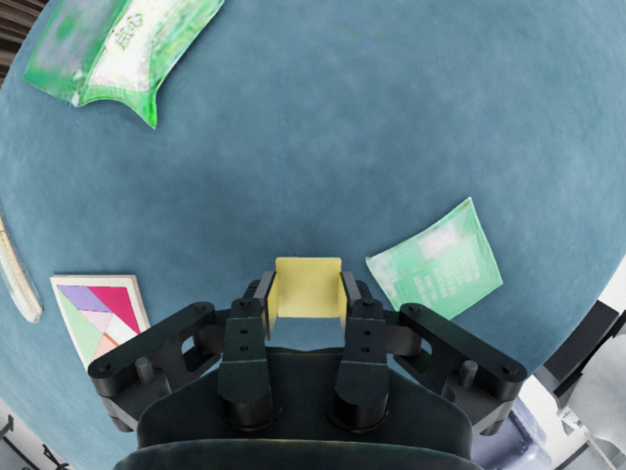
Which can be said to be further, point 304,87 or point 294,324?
point 294,324

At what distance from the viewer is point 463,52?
166 millimetres

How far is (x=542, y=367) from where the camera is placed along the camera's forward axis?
30.5 centimetres

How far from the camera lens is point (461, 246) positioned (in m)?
0.196

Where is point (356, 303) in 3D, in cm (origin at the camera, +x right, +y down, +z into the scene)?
(1.8, 2.8, 11.4)

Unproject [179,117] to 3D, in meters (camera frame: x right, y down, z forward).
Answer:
(-0.095, -0.084, 0.178)

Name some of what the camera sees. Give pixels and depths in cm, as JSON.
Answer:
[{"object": "yellow square block", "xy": [306, 278], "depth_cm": 15.5}, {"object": "green tangram block", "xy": [89, 338], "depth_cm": 21.7}, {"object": "green square packet", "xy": [450, 246], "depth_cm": 19.6}, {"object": "red triangle tangram block", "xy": [123, 311], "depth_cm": 20.8}, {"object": "purple parallelogram tangram block", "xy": [82, 296], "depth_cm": 20.5}, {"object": "tangram puzzle tray", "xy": [128, 279], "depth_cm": 20.0}]

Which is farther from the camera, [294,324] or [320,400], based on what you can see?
[294,324]

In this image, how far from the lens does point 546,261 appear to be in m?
0.207

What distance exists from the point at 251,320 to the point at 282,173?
0.121 meters

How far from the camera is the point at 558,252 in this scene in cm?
20.5

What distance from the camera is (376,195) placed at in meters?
0.193

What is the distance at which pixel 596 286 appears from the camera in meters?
0.217

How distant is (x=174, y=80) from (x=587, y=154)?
0.371 m

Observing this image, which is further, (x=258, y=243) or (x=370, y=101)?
(x=258, y=243)

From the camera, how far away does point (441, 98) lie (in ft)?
0.576

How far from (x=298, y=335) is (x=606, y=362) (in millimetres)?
417

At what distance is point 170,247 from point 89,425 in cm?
36.2
